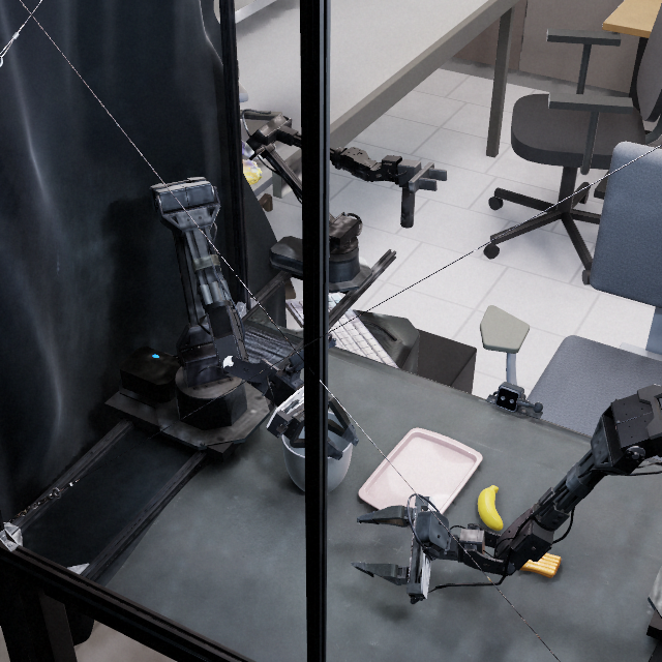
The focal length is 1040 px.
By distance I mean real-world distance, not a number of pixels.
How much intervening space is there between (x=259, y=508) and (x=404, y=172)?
29.07 inches

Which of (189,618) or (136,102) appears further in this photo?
(136,102)

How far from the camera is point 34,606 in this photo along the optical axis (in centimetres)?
176.3

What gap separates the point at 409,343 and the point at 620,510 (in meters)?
0.896

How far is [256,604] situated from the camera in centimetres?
162.3

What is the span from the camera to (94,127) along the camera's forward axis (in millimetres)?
1775

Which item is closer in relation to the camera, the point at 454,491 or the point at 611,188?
the point at 454,491

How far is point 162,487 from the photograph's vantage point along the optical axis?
5.906 ft

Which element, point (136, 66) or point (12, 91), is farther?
point (136, 66)

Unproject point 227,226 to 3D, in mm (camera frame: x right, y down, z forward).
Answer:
(-215, -217, 2139)

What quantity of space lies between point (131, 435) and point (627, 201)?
52.92 inches

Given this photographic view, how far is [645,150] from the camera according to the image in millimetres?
2453

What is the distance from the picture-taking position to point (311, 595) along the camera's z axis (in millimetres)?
1332

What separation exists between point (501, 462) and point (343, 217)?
0.700 metres

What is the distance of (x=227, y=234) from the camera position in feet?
7.054

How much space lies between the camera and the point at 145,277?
2.033 meters

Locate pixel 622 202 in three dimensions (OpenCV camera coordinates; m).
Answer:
(0.712, -0.315, 2.533)

